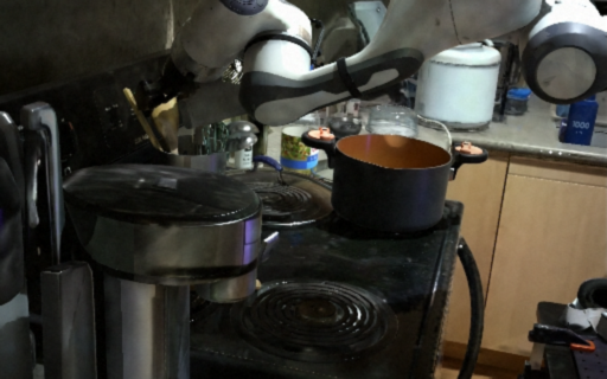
Find the depth of the wooden utensil near x=153, y=140. Tell me briefly.

The depth at the wooden utensil near x=153, y=140 is 3.9 feet.

How far into the scene is the dark pot near x=370, y=167, counting from the camera? Answer in a sentence.

The dark pot near x=370, y=167 has a depth from the camera of 4.3 feet.

Along the viewing direction, how far away is pixel x=471, y=137? Tell me briefly.

The depth at pixel x=471, y=137 is 7.5 feet.

pixel x=438, y=69 further from lens than pixel x=151, y=159
Write 1 for yes and 0 for no.

1

